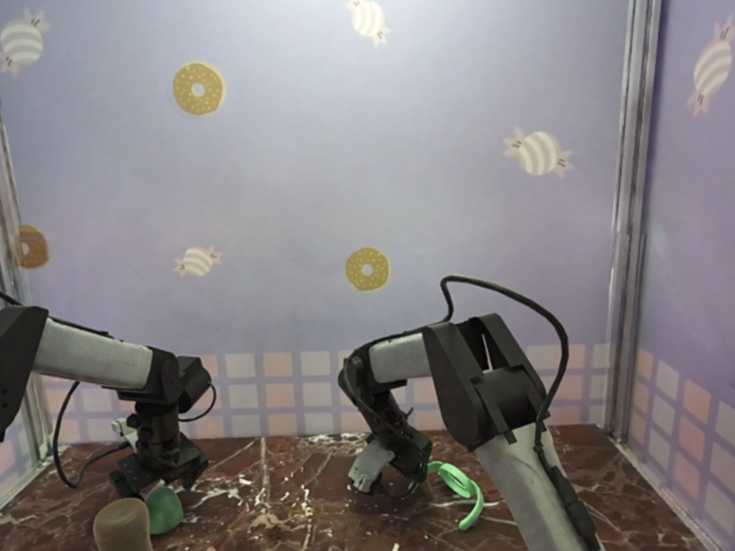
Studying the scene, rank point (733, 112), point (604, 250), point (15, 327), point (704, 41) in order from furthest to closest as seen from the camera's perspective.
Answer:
point (604, 250), point (704, 41), point (733, 112), point (15, 327)

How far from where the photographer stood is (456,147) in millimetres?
908

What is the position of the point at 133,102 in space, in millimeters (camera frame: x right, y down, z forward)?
(-434, -321, 890)

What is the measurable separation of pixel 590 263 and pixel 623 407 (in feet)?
1.053

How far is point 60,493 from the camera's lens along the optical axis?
84.0 centimetres

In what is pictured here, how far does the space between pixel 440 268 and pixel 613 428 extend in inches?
20.00

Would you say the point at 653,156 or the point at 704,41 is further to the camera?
the point at 653,156

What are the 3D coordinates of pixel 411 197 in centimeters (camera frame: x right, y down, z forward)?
(8.5, -15.1, 92.3)

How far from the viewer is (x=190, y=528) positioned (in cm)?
74.2

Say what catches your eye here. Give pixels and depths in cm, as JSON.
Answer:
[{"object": "green bottle handle", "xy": [460, 489], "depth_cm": 80.4}]

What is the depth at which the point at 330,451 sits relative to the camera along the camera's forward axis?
36.86 inches

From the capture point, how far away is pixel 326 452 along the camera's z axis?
934 millimetres

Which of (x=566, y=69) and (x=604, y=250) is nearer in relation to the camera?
(x=566, y=69)

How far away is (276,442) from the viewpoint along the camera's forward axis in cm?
97.7

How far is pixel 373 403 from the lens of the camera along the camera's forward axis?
709 millimetres

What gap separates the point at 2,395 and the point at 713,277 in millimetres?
926

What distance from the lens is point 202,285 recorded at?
3.128 feet

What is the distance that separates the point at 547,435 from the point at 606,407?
63.0cm
